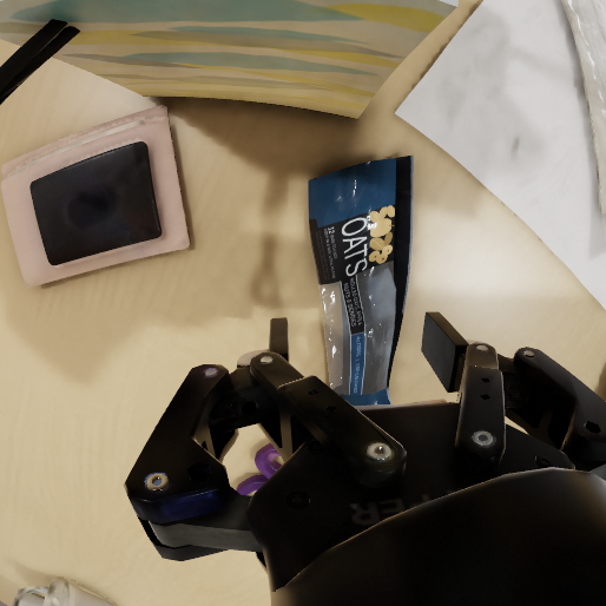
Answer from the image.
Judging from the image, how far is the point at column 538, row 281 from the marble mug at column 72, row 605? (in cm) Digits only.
58.2
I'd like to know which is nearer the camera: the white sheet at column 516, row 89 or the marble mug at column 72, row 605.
white sheet
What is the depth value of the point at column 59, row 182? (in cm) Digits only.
15.7
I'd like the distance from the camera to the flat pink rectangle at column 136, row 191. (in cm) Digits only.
16.4
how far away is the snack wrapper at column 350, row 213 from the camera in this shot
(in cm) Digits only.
16.4
